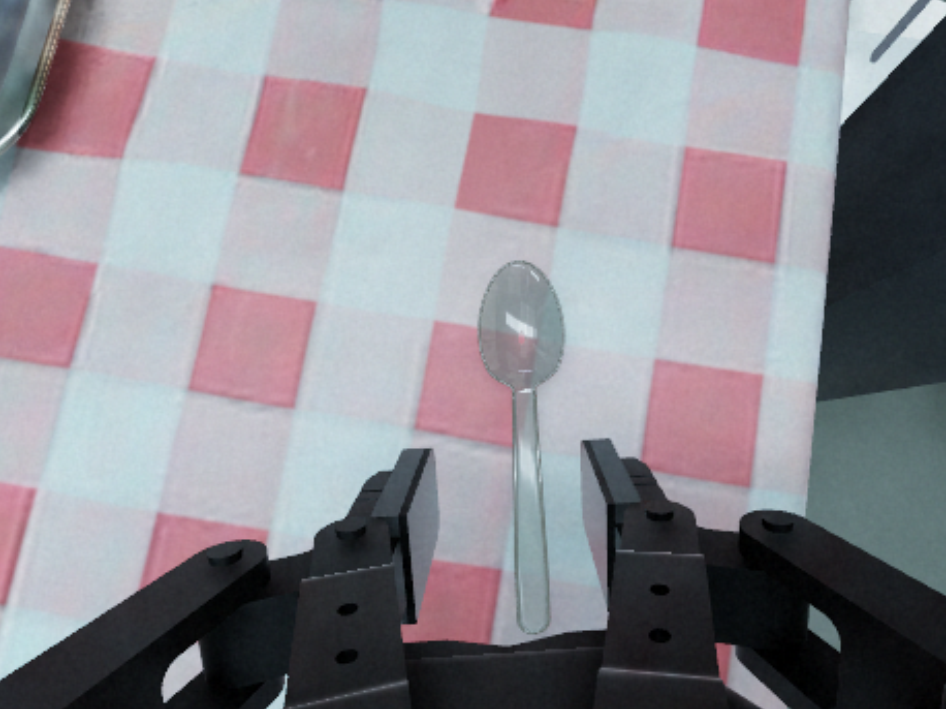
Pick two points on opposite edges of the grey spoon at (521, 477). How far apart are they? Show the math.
Actual size: about 12.6 cm
Endpoints: (521, 260), (521, 630)
Size in pixels = 630 - 260 = 370 px
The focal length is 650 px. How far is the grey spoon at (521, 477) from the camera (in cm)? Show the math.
Depth = focal length * actual size / size in pixels = 650 * 12.6 / 370 = 22.1 cm
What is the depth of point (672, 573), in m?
0.085
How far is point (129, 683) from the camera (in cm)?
8.0
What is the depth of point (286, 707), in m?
0.064
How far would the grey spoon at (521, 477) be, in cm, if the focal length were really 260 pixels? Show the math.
Depth = focal length * actual size / size in pixels = 260 * 12.6 / 370 = 8.9 cm
